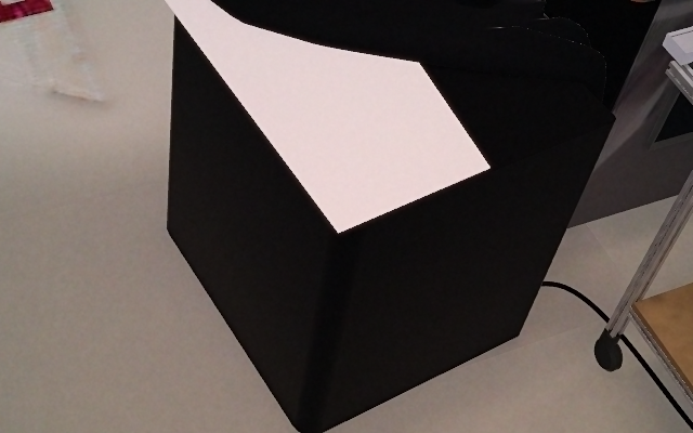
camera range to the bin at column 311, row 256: 4.3 feet
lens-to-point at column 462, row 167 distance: 4.2 feet
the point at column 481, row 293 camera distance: 5.1 feet
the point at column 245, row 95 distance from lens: 4.3 feet
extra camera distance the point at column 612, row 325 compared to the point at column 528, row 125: 1.1 feet
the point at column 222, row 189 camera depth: 4.9 feet
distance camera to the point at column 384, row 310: 4.6 feet
